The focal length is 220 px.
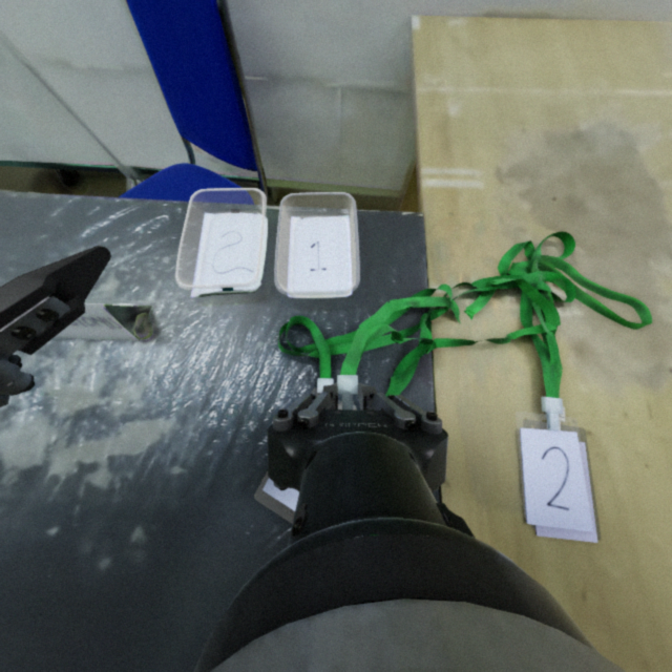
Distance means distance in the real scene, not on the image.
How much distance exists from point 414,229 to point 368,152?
71.2 centimetres

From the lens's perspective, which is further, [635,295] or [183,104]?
[183,104]

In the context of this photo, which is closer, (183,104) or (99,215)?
(99,215)

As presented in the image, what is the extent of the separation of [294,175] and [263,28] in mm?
396

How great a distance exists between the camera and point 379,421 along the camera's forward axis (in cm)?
12.3

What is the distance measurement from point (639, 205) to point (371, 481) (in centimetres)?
65.8

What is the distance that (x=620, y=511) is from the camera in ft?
0.839

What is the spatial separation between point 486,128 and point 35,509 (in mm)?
900

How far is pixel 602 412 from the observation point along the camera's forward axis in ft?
0.937

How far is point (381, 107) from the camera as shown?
711 mm

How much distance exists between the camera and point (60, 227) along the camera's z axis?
363mm

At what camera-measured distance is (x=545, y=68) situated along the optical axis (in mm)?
478

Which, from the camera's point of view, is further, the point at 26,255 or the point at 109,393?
the point at 26,255

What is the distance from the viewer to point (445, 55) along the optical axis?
0.490 m

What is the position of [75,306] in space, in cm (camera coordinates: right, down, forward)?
(-12.7, -1.5, 10.6)

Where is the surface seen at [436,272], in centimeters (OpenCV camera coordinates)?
(15.6, -9.9, 34.1)

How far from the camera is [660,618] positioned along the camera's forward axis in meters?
0.230
